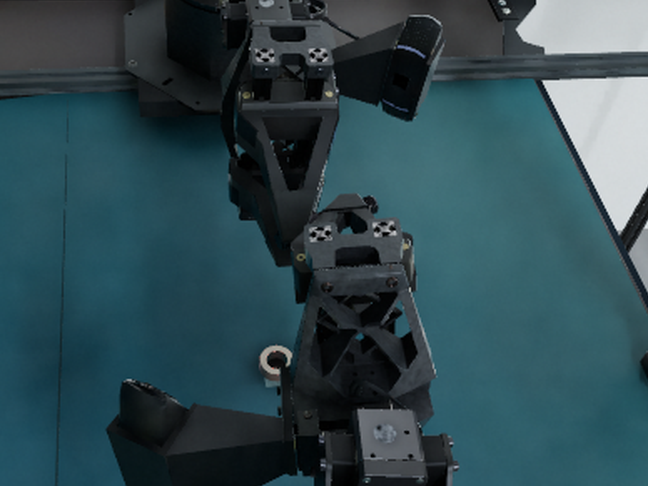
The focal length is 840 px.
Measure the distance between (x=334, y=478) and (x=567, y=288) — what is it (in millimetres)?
406

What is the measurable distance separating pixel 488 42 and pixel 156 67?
0.369 meters

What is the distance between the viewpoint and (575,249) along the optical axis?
0.731m

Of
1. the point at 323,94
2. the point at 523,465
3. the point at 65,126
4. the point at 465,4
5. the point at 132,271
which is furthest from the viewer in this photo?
the point at 465,4

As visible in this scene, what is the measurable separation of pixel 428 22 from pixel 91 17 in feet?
1.533

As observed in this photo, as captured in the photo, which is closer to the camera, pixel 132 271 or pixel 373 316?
pixel 373 316

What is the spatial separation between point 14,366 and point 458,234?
1.231 feet

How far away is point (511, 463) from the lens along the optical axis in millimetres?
593

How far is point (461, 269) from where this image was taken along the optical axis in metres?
0.703

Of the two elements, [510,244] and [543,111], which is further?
[543,111]

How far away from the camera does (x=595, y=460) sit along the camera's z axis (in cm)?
60.2

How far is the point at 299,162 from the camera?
1.799ft

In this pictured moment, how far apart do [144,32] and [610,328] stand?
1.659 feet

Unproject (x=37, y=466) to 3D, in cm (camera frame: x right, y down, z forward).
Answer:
(-19.1, 14.9, 55.7)

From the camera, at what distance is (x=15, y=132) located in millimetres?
754

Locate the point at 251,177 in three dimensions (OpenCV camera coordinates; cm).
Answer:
(-4.6, -4.2, 53.3)

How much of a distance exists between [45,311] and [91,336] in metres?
0.042

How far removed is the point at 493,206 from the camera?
2.476ft

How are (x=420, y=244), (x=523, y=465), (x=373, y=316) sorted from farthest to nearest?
(x=420, y=244), (x=523, y=465), (x=373, y=316)

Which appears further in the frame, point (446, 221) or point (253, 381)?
point (446, 221)

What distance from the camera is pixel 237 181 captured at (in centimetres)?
53.0

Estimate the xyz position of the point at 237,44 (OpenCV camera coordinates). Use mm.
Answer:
(-58, -134, 564)

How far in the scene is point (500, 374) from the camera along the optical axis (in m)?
0.640
